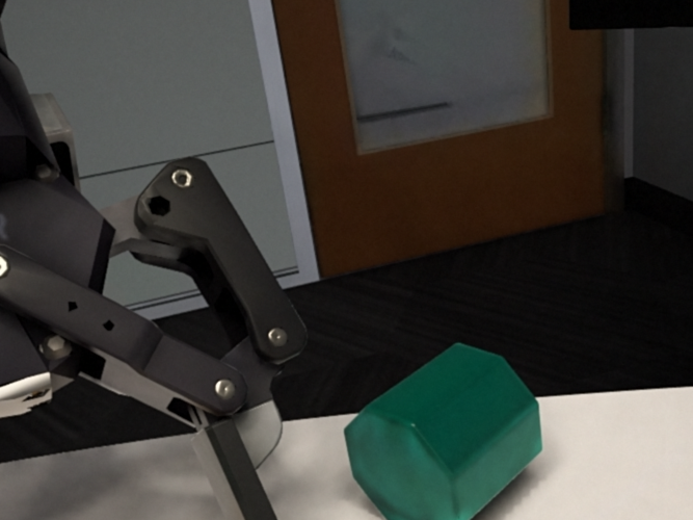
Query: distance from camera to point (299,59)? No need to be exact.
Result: 201 centimeters
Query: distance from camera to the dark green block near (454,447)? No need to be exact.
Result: 20 centimeters
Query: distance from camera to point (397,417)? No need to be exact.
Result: 20 centimeters
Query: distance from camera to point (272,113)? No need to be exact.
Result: 203 centimeters
